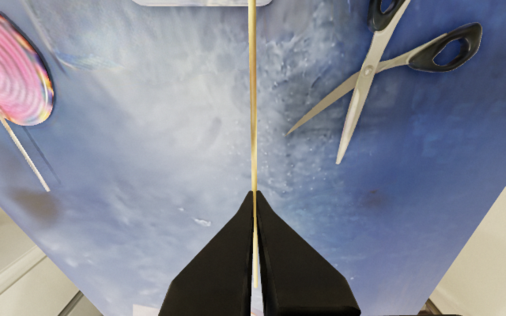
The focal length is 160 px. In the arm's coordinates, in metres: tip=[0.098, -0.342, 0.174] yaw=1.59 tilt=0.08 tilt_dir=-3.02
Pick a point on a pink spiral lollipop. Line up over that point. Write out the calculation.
Pink spiral lollipop: pixel (16, 60)
Spot straight below the gripper: (253, 143)
Offset right in the image ≈ -0.276 m
Offset up in the image ≈ 0.107 m
Image right, in the arm's axes = (cos(yaw), sin(yaw)) = (cos(1.59), sin(1.59)) = (-0.019, 1.000)
Image up, in the arm's axes = (-sin(yaw), cos(yaw)) = (-1.000, -0.019)
Move = offset right × image right + offset up × image up = -0.276 × (-0.019, 1.000) + 0.107 × (-1.000, -0.019) = (-0.102, -0.278) m
New position = tip + move = (0.098, -0.342) + (-0.102, -0.278) = (-0.004, -0.620) m
Distance to move = √((-0.102)² + (-0.278)²) = 0.296 m
Lined up before the move (within 0.02 m)? 0.296 ≥ 0.02, so no
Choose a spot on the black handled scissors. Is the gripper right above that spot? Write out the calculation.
Black handled scissors: pixel (374, 24)
Spot straight below the gripper: (253, 143)
Offset right in the image ≈ 0.129 m
Offset up in the image ≈ 0.135 m
Image right, in the arm's axes = (cos(yaw), sin(yaw)) = (cos(1.59), sin(1.59)) = (-0.019, 1.000)
Image up, in the arm's axes = (-sin(yaw), cos(yaw)) = (-1.000, -0.019)
Move = offset right × image right + offset up × image up = 0.129 × (-0.019, 1.000) + 0.135 × (-1.000, -0.019) = (-0.137, 0.126) m
New position = tip + move = (0.098, -0.342) + (-0.137, 0.126) = (-0.039, -0.216) m
Distance to move = √((-0.137)² + 0.126²) = 0.186 m
Lined up (within 0.02 m)? 0.186 ≥ 0.02, so no
